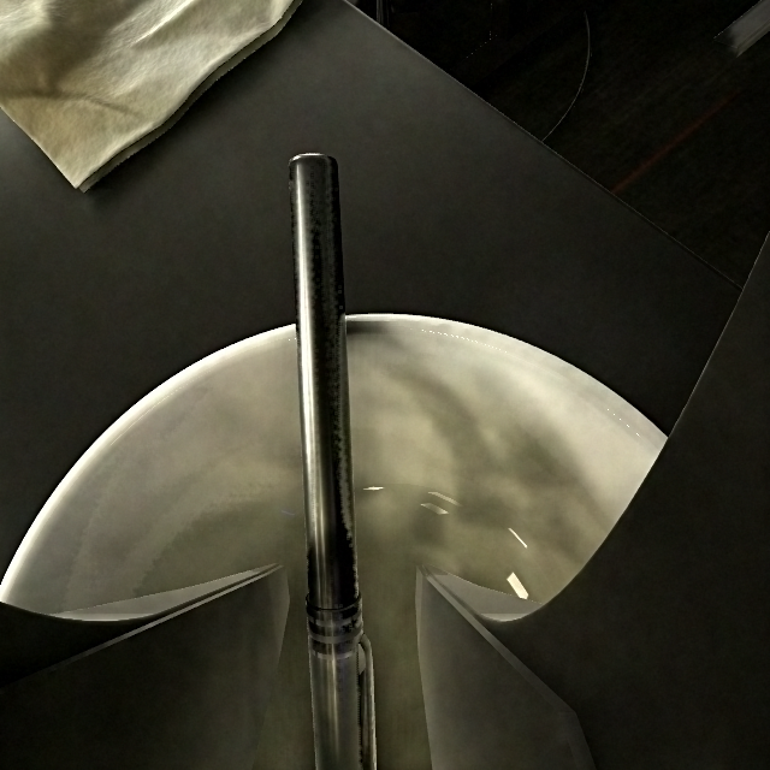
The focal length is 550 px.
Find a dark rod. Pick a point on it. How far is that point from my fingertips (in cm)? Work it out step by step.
Where the fingertips would meet: pixel (351, 580), depth ≈ 11.9 cm
Dark rod: pixel (314, 246), depth ≈ 9.4 cm
Ahead = object depth - fingertip depth = 9.4 - 11.9 = -2.5 cm
Right of the fingertips ≈ -0.5 cm
Down from the fingertips ≈ -6.7 cm
Distance = √(ahead² + right² + down²) = √((-2.5)² + (-0.5)² + (-6.7)²) = 7.2 cm
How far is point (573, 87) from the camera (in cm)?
108.0
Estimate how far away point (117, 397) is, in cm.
18.2
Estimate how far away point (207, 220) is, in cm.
20.2
